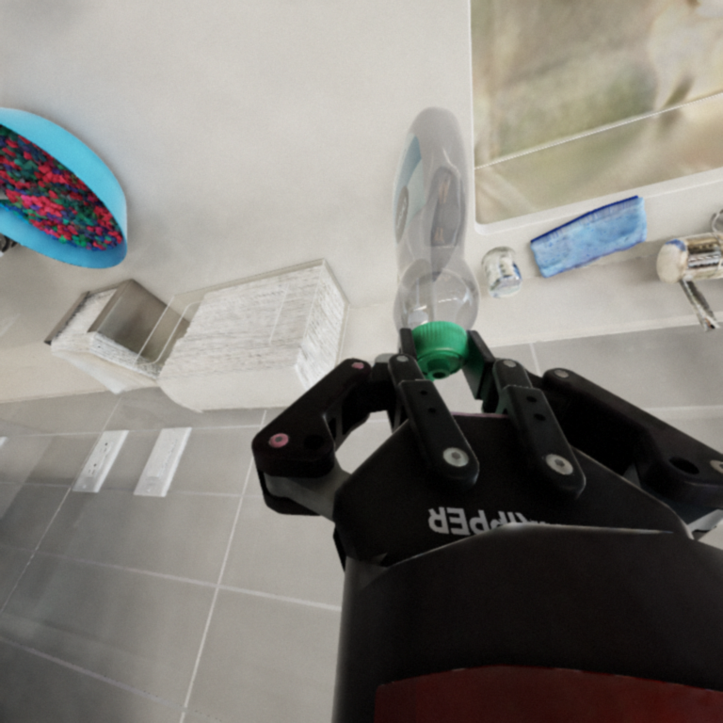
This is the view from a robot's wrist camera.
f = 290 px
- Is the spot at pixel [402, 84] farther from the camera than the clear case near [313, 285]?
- no
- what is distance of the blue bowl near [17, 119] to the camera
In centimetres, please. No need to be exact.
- 26 cm
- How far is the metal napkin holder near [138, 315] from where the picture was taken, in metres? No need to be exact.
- 0.49 m
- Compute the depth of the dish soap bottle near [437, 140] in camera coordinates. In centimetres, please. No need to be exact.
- 19 cm
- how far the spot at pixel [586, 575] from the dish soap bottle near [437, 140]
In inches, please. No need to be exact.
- 9 in
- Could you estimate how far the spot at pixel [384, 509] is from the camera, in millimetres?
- 67 mm
